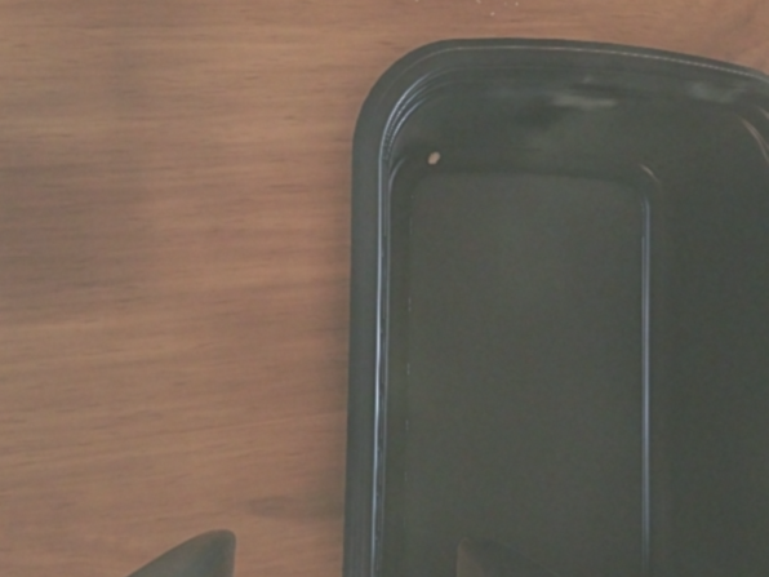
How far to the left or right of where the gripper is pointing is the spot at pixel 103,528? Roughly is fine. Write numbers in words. Seven centimetres to the left.
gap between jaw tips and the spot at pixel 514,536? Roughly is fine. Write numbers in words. Eleven centimetres.
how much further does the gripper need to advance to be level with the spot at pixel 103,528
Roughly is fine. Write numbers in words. Seven centimetres.
